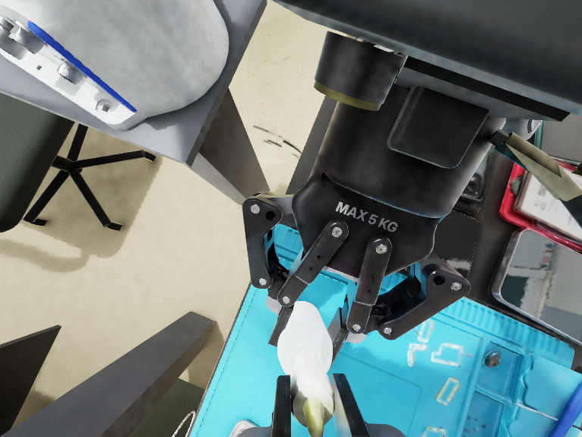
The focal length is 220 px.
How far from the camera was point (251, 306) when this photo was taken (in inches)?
8.05

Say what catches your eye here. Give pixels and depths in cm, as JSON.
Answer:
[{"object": "smartphone", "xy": [520, 280], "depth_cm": 20.0}]

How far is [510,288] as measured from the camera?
199 mm

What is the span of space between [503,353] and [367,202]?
21.8 cm

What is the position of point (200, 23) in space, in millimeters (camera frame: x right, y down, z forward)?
(-74, -159, 179)

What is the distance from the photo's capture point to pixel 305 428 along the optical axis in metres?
0.192

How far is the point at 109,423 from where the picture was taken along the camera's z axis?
393 millimetres

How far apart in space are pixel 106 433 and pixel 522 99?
657 millimetres

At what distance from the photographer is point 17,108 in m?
0.582

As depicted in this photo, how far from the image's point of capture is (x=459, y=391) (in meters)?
0.195

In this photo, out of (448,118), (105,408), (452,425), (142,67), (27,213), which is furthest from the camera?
(27,213)

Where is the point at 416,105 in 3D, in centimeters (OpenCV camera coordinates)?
(4.3, -3.8, 7.4)

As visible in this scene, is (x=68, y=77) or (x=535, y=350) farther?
(x=535, y=350)

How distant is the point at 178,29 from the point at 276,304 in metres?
0.216

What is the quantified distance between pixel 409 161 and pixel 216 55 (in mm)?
211

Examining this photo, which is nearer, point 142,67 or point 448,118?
point 448,118

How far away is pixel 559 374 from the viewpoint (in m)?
0.186

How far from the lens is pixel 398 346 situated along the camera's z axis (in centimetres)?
20.0
